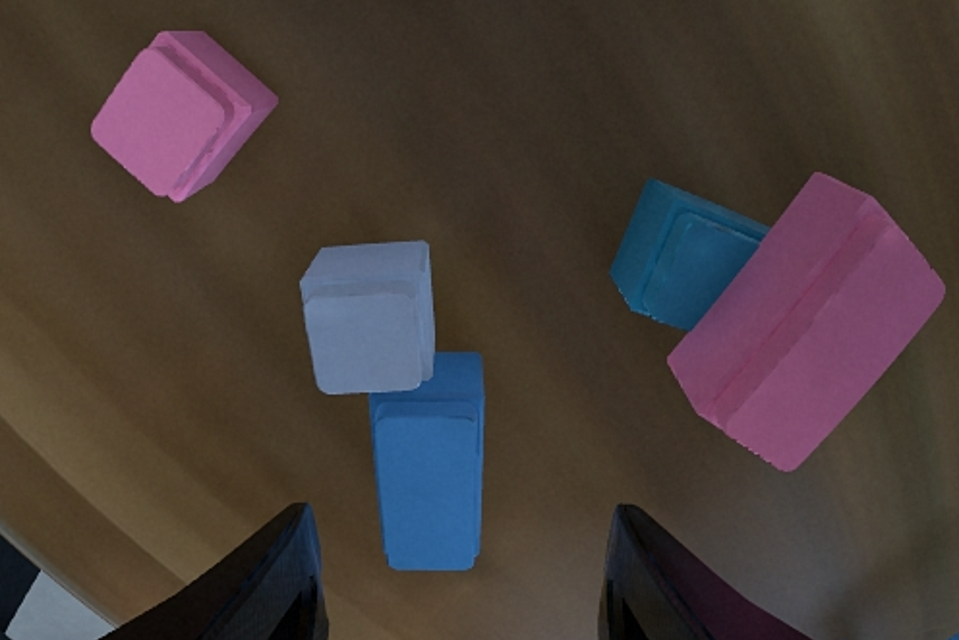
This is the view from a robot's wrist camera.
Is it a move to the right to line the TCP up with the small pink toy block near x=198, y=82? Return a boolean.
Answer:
false
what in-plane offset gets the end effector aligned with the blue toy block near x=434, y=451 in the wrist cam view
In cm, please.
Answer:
left by 0.4 cm, up by 0.9 cm
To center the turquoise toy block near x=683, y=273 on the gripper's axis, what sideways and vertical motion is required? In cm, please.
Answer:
right by 3.4 cm, up by 4.1 cm
